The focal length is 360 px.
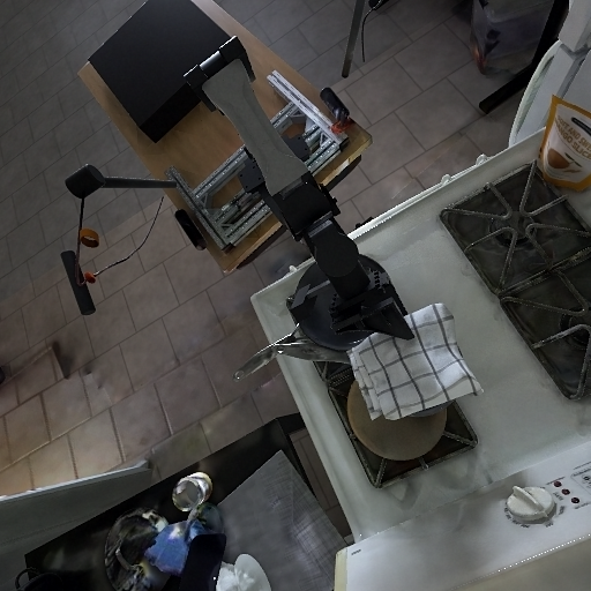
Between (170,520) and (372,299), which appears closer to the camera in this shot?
(372,299)

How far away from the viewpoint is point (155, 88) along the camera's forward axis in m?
1.27

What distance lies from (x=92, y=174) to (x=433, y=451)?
2.833 feet

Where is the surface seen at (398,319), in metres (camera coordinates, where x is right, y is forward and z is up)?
(0.156, 0.544, -0.036)

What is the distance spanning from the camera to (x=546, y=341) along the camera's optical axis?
647mm

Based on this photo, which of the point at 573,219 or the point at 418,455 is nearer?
the point at 418,455

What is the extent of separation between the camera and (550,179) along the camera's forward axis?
0.73 meters

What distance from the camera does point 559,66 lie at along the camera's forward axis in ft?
2.33

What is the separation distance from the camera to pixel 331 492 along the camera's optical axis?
156.5 centimetres

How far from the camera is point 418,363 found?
1.851ft

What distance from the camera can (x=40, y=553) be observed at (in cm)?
107.6

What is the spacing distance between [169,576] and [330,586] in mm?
425

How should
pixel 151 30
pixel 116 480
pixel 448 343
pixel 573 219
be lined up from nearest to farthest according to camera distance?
1. pixel 448 343
2. pixel 573 219
3. pixel 151 30
4. pixel 116 480

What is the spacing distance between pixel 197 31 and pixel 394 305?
1.30m

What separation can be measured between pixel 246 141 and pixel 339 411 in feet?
1.79

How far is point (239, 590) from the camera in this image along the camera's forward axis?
856mm

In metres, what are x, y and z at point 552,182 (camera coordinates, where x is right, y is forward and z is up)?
(0.526, 0.737, 0.230)

